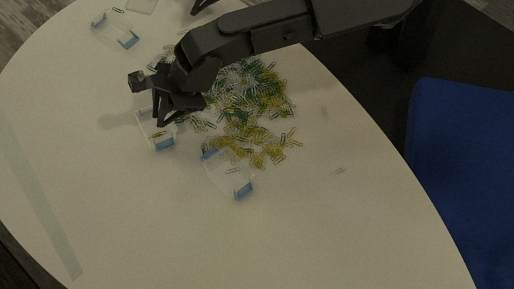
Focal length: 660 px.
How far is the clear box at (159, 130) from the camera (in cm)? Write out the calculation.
Real size ≈ 9.3 cm
Opposite edges: (146, 104), (168, 147)
Size in pixels = √((168 − 146)² + (147 − 104)²) = 48 px
Depth = focal length × real size ÷ size in pixels = 660 × 9.3 ÷ 48 = 127.9 cm
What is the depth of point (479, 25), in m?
1.893
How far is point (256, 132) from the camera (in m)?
1.255
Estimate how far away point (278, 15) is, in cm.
107.0
